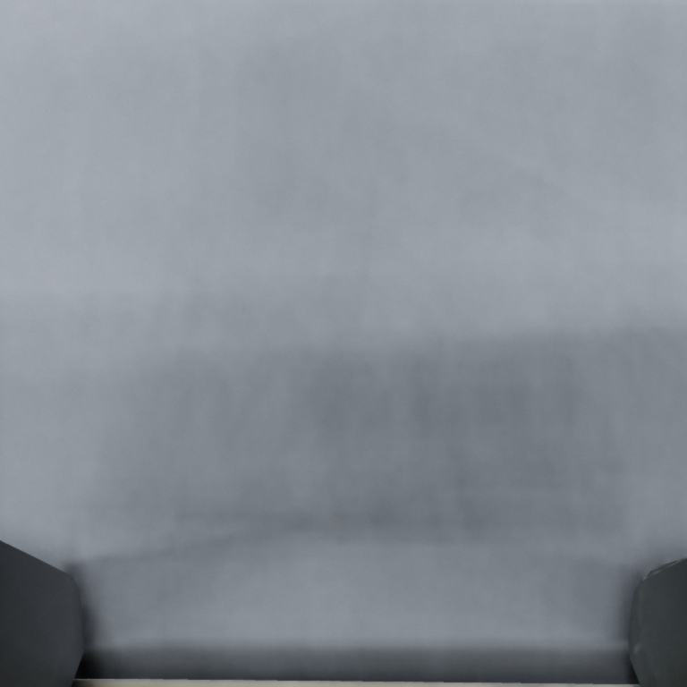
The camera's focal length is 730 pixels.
The camera is separated from the spot at (127,544) by 9.3 cm.
Measured from the camera, the spot at (463,588) is 9.2 cm away.
The distance between the lens and the spot at (343,90) is 9.5 cm.
In this image, the depth of the spot at (453,525) is roughly 9.3 cm.
The straight-line distance between the spot at (110,657) and the spot at (453,525) is 4.6 cm.
As far as I can tell, the spot at (110,657) is 9.2 cm from the camera.
The camera is separated from the spot at (521,479) by 9.3 cm.
